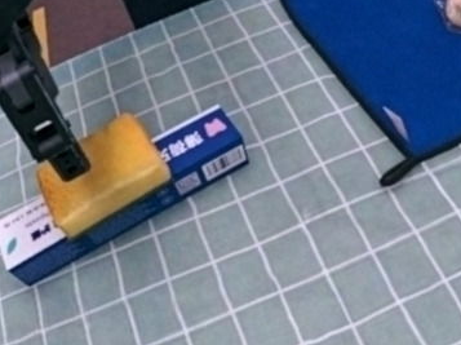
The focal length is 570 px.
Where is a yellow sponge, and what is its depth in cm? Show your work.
Position in the image: (103, 197)
Edge pixels: (47, 207), (153, 144)
Span in pixels = √((153 - 47)² + (207 - 144)²) = 123 px
Real span ≈ 9.7 cm
Depth = focal length · real span / span in pixels = 570 · 9.7 / 123 = 45.0 cm
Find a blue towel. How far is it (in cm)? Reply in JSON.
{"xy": [394, 58], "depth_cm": 53.0}
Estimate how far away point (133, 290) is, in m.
0.453
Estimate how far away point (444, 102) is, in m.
0.489
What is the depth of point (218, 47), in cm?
59.3
